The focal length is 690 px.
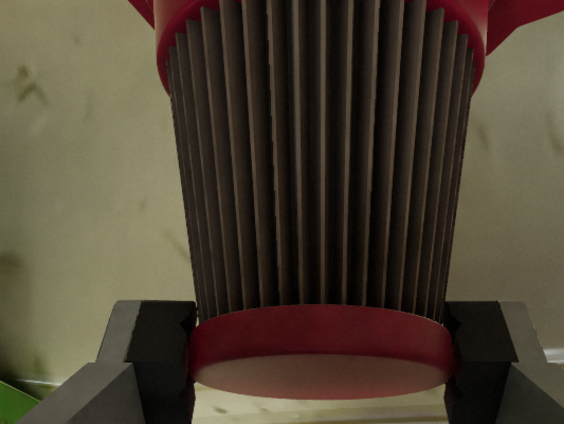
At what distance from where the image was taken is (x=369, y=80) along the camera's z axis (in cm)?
11.8

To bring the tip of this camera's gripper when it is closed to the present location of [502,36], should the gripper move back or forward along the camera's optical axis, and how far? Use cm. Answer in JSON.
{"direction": "forward", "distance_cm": 4.5}

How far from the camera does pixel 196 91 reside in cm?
12.8

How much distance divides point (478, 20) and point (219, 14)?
51 millimetres

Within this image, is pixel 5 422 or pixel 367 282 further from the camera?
pixel 5 422

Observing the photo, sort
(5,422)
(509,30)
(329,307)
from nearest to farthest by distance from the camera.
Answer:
(329,307)
(509,30)
(5,422)

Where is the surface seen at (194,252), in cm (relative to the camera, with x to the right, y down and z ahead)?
(-1.6, 0.7, 12.6)

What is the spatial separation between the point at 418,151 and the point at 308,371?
4.3 cm

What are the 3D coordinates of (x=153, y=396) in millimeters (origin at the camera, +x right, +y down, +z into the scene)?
(-23, 33, 122)

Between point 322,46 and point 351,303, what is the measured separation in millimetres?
44

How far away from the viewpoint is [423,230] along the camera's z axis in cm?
12.0

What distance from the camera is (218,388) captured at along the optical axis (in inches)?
5.27

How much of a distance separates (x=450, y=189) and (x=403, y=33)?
3.0cm

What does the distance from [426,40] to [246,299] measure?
0.191 feet

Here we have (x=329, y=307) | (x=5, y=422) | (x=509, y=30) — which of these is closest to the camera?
(x=329, y=307)

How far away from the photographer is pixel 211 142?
0.413 ft

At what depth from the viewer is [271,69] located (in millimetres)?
118

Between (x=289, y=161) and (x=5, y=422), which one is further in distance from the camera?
(x=5, y=422)

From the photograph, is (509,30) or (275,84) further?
(509,30)

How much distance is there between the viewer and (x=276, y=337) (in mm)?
105

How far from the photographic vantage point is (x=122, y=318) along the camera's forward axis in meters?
0.125

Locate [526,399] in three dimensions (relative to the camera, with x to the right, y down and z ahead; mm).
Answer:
(41, 31, 114)

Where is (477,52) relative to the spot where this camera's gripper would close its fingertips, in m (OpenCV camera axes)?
(0.033, -0.054, 0.003)

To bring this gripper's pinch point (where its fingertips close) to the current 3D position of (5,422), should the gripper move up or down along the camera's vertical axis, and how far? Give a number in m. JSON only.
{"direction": "down", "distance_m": 0.067}

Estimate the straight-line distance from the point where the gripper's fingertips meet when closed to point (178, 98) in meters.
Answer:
0.052

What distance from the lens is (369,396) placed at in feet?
0.461
